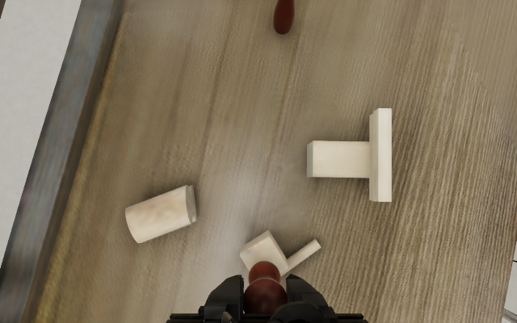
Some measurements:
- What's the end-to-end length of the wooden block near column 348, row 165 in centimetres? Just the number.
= 5.0
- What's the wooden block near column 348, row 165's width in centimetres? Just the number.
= 2.9
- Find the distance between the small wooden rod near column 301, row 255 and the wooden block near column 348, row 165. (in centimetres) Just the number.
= 8.8
